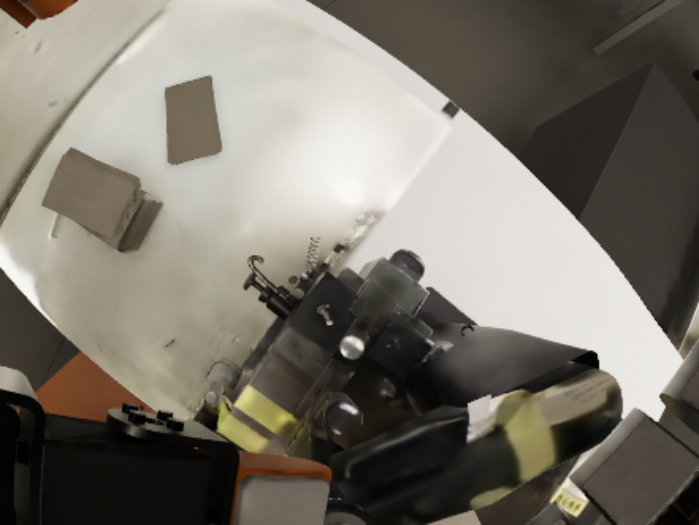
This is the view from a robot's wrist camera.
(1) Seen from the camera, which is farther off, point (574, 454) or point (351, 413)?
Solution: point (351, 413)
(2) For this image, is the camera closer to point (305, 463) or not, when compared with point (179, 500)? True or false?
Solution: false
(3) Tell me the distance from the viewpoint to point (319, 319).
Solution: 32.2 centimetres
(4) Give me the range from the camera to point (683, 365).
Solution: 8.0 centimetres
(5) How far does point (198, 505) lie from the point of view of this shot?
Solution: 6.7 centimetres
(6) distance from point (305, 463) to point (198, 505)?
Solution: 3.3 centimetres
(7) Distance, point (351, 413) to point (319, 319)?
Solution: 8.8 centimetres
